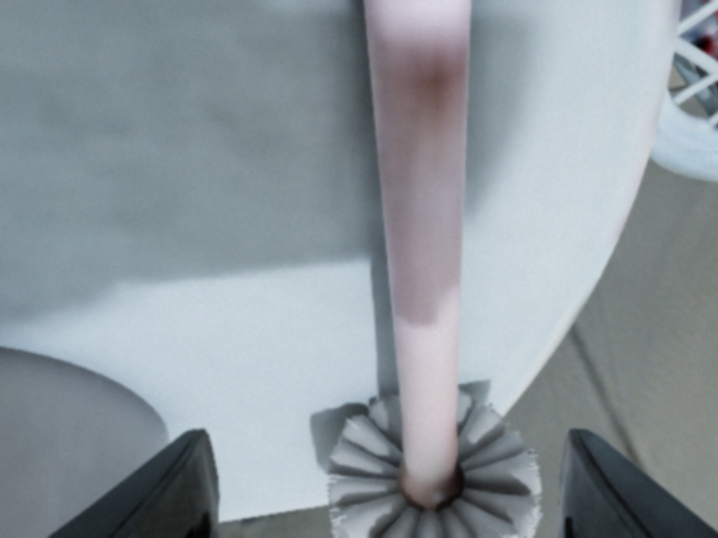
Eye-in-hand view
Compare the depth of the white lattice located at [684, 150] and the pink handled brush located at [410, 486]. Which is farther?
The white lattice.

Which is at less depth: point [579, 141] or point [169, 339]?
Point [579, 141].

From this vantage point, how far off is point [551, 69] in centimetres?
14.8 cm.

